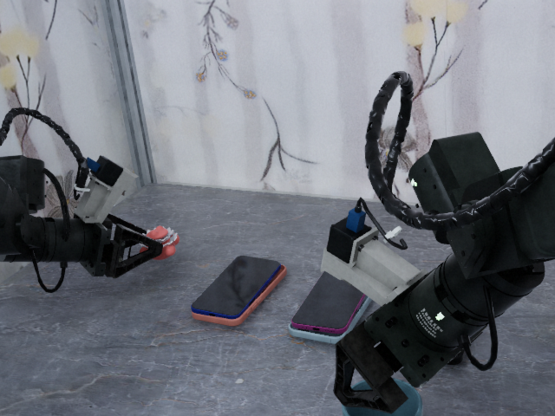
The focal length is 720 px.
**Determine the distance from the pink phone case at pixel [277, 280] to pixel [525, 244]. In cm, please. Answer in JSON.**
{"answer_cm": 60.5}

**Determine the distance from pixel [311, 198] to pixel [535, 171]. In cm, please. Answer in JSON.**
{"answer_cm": 88.0}

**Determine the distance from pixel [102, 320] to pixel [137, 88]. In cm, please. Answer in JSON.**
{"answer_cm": 55.4}

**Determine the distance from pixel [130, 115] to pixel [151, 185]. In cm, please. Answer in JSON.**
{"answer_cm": 14.0}

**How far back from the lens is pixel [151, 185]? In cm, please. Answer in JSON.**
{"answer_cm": 140.2}

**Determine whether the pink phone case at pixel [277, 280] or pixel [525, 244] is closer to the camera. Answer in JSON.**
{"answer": "pixel [525, 244]"}

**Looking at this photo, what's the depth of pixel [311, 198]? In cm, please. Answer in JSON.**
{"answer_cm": 126.9}

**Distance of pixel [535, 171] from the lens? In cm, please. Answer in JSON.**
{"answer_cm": 39.3}

